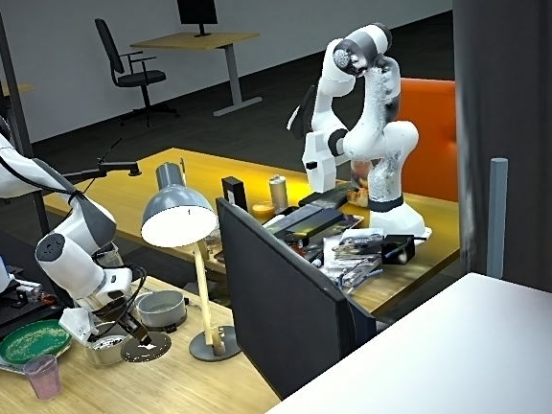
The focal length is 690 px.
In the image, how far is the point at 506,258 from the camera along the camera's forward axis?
0.951 m

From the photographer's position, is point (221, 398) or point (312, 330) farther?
point (221, 398)

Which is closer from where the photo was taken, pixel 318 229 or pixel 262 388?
pixel 262 388

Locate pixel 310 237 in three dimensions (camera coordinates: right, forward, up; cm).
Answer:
(12.4, 243.4, -10.7)

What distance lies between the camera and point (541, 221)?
3.301 ft

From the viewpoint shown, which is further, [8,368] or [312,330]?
[8,368]

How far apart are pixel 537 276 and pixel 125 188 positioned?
2461 mm

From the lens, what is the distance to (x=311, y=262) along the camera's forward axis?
2262 millimetres

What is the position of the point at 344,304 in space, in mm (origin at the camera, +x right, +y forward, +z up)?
(94, 940, -134)

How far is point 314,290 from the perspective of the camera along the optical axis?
3.274 feet

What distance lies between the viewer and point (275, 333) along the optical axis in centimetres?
121.8

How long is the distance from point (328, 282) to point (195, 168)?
243.7cm

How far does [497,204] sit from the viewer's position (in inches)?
32.33

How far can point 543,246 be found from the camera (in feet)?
3.369

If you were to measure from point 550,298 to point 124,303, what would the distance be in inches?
39.44

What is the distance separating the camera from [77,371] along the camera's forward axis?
67.40 inches

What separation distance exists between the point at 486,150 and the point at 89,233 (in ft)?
3.121

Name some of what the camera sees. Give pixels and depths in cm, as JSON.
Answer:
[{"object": "green plate", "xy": [35, 347], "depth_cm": 179.3}, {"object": "desk lamp", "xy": [176, 206], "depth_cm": 135.4}, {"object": "booklet", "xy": [357, 237], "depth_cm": 224.8}, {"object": "dark lid", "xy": [158, 342], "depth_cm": 164.2}, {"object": "gray container", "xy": [171, 298], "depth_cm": 192.0}]
